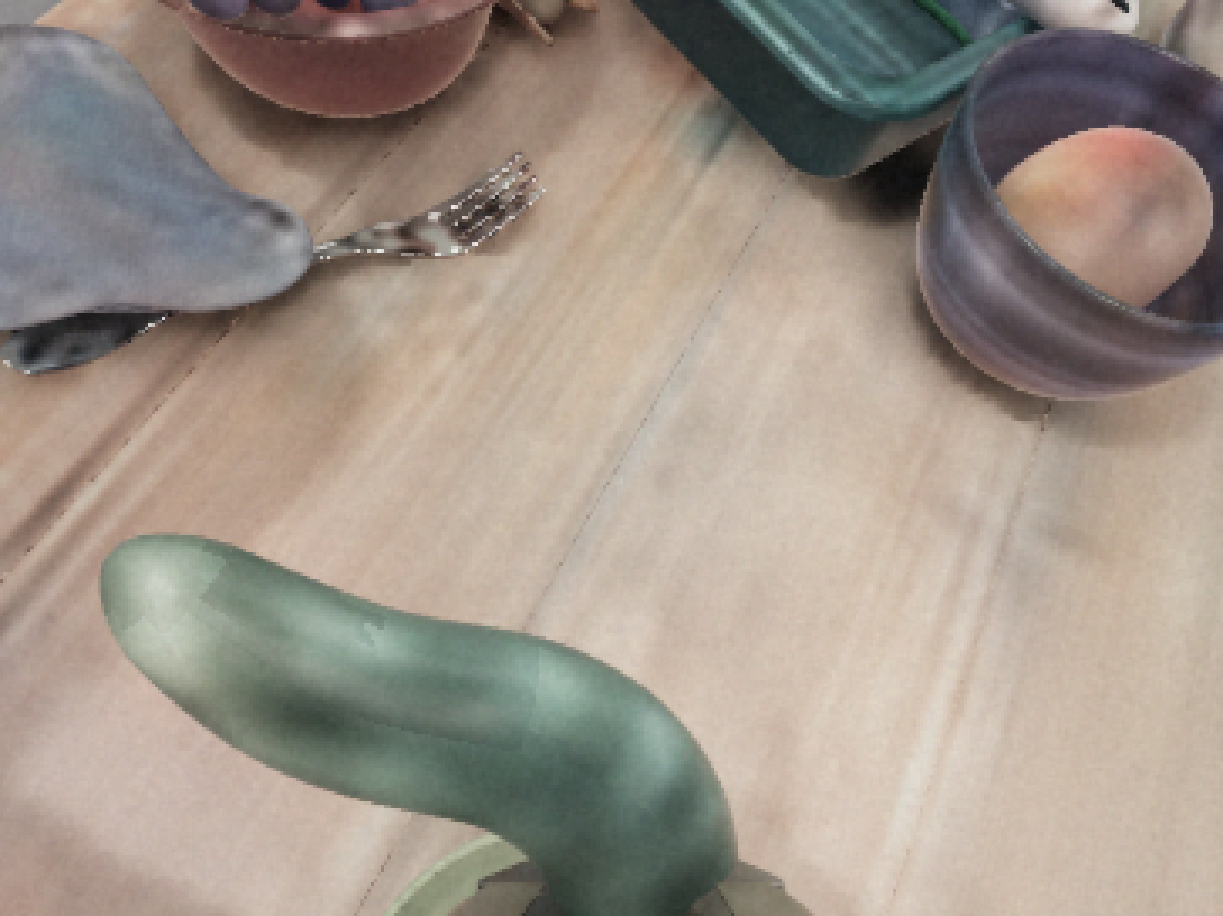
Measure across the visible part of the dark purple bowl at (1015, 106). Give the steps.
Real size ≈ 14.2 cm
Edges: (1069, 400), (1183, 57)
Apparent size = √((1183 - 1069)² + (400 - 57)²) = 361 px
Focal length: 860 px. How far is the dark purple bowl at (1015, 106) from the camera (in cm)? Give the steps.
Depth = focal length × real size / apparent size = 860 × 14.2 / 361 = 33.8 cm
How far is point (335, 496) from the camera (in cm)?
29.6
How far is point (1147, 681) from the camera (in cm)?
32.7
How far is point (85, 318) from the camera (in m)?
0.300
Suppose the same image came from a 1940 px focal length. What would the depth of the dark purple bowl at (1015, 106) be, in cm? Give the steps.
Depth = focal length × real size / apparent size = 1940 × 14.2 / 361 = 76.3 cm
